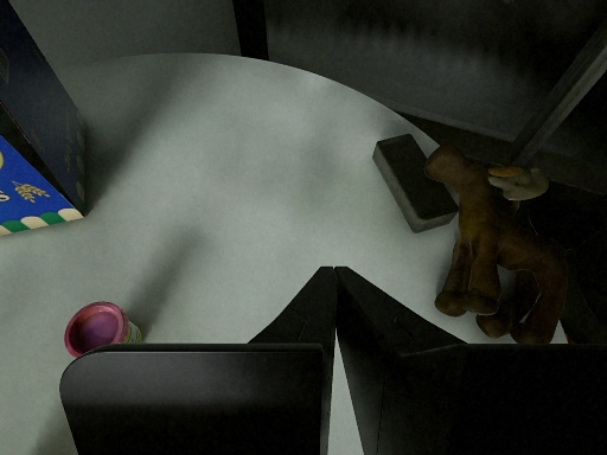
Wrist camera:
The distance from the camera to the spot at pixel (199, 200) is 432 millimetres.
Looking through the camera, the dark grey block near (398, 166) is about 422 millimetres away.
Behind the spot at pixel (350, 114), at a greater camera distance, sits the spot at pixel (180, 5), by 727 millimetres.
The image puts the spot at pixel (21, 329) at a depth of 353 millimetres.
Checking the spot at pixel (126, 279) against the spot at pixel (174, 155), the one with less depth is the spot at pixel (126, 279).
The spot at pixel (475, 159) appears at a camera distance of 1851 millimetres.
